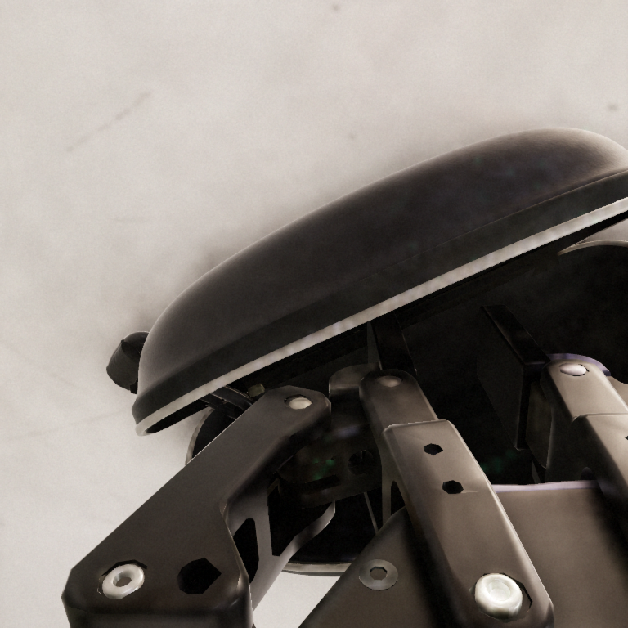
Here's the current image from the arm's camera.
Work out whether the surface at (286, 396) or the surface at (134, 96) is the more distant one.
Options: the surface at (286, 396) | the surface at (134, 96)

the surface at (134, 96)

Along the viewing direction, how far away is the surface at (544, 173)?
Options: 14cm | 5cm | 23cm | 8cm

14cm

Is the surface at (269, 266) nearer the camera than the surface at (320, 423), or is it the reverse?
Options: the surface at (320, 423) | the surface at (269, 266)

the surface at (320, 423)

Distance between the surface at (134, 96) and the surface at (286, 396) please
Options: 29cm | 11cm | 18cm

11cm

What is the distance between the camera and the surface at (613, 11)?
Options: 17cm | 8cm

17cm

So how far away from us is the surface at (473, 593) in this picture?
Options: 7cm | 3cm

7cm

